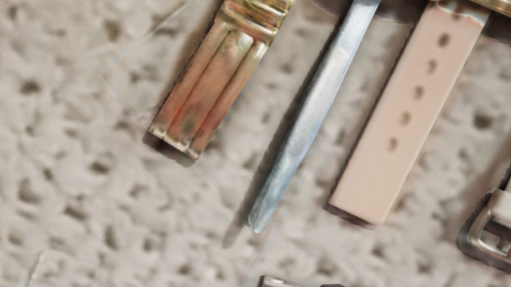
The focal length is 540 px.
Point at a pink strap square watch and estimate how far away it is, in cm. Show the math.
Position in the image: (427, 59)
Opposite edges: (382, 92), (436, 119)
Apparent size = √((436 - 382)² + (119 - 92)²) = 60 px
Physical size ≈ 1.7 cm
Distance = focal length · physical size / apparent size = 540 · 1.7 / 60 = 15.3 cm
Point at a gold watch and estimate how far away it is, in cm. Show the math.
Position in the image: (209, 76)
Opposite edges: (203, 41), (253, 69)
Apparent size = √((253 - 203)² + (69 - 41)²) = 57 px
Physical size ≈ 1.6 cm
Distance = focal length · physical size / apparent size = 540 · 1.6 / 57 = 15.2 cm
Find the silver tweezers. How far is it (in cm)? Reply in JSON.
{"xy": [353, 31], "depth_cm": 14.7}
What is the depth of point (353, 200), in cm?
15.4
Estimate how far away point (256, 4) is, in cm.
14.5
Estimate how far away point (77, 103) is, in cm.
15.5
